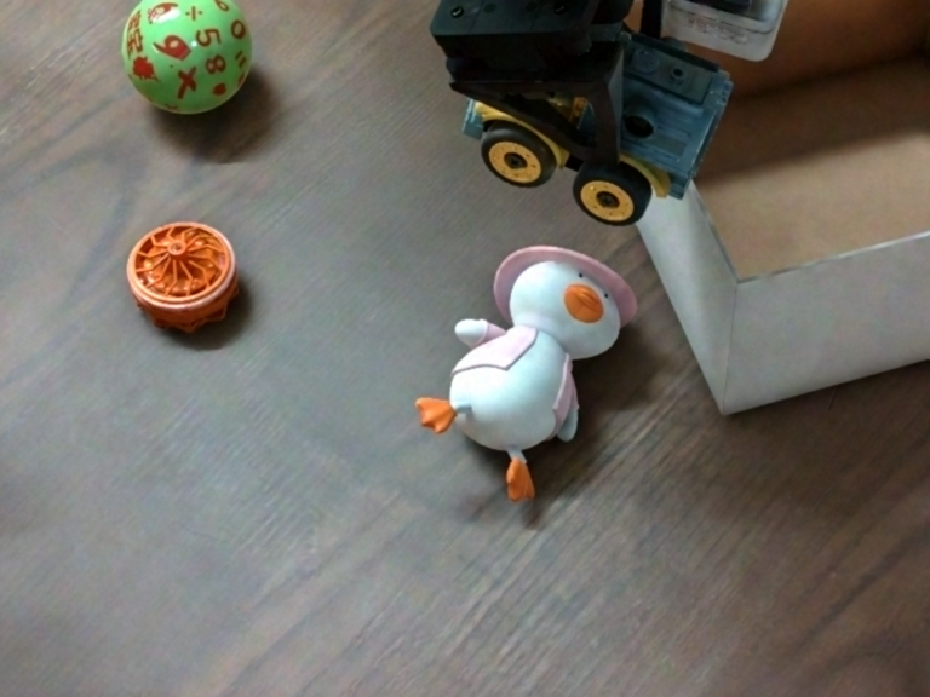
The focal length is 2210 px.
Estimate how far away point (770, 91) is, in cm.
113.7
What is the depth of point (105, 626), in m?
0.973
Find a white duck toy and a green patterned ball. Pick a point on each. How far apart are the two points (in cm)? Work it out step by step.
White duck toy: at (520, 392), depth: about 98.2 cm
Green patterned ball: at (179, 34), depth: about 109.1 cm
Offset across the image: about 24.1 cm
Depth offset = 109.1 - 98.2 = 10.9 cm
Straight-line distance = sqrt(offset across the image^2 + depth offset^2) = sqrt(24.1^2 + 10.9^2) = 26.5 cm
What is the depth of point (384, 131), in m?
1.132
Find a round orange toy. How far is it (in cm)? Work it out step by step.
Location: (187, 260)
Opposite edges: (170, 223), (197, 330)
Size in pixels = sqrt((197 - 170)^2 + (330 - 223)^2) = 110 px
Physical size: about 5.4 cm
Depth = focal length * physical size / size in pixels = 2210 * 5.4 / 110 = 108.5 cm
